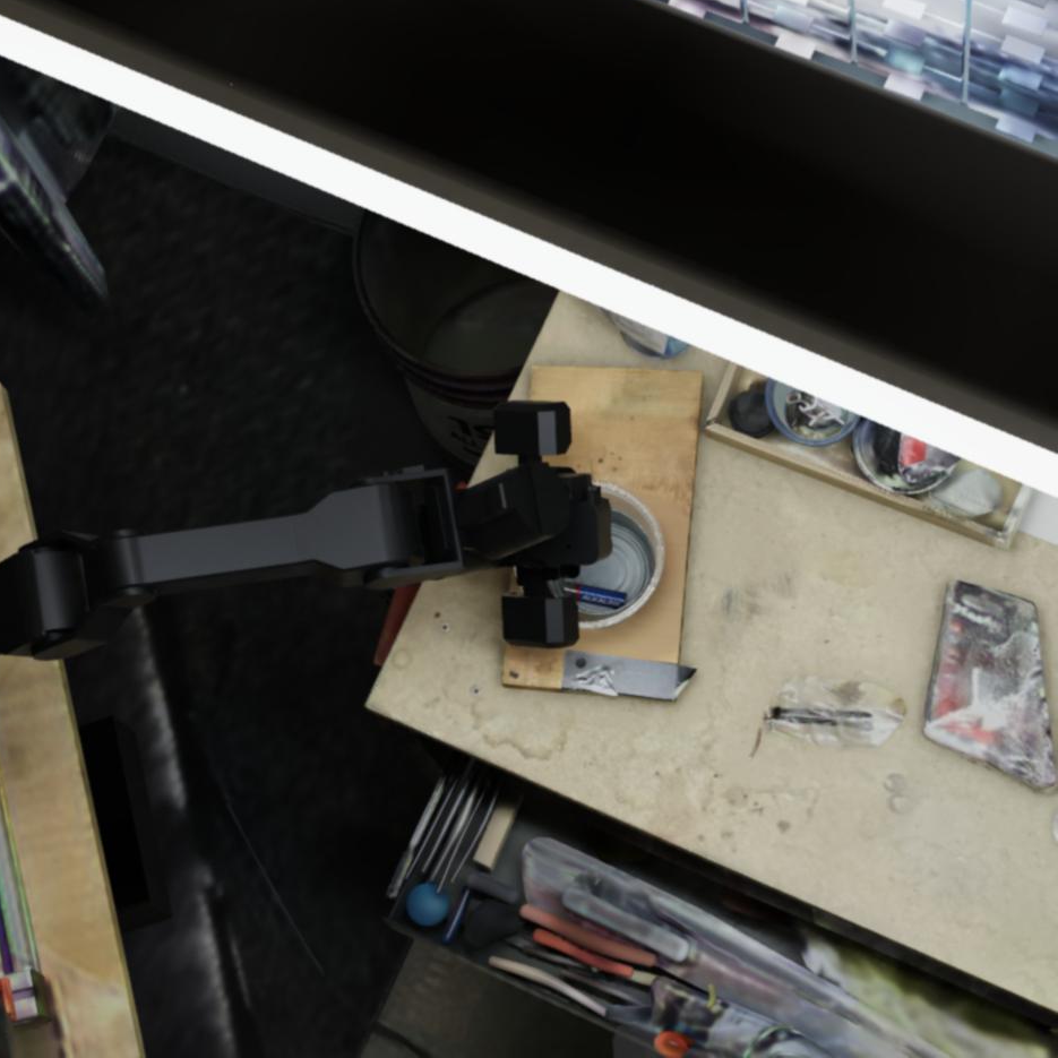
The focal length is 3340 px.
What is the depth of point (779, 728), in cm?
260.4
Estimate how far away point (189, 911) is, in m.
3.581
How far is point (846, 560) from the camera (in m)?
2.631
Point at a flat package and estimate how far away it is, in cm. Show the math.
Location: (1009, 736)
Opposite edges: (986, 765), (1015, 595)
Span in the image = sqrt((1015 - 986)**2 + (765 - 595)**2) = 172 px
Physical span ~ 13.5 cm
Depth = focal length * physical span / span in the image = 3340 * 13.5 / 172 = 262.2 cm
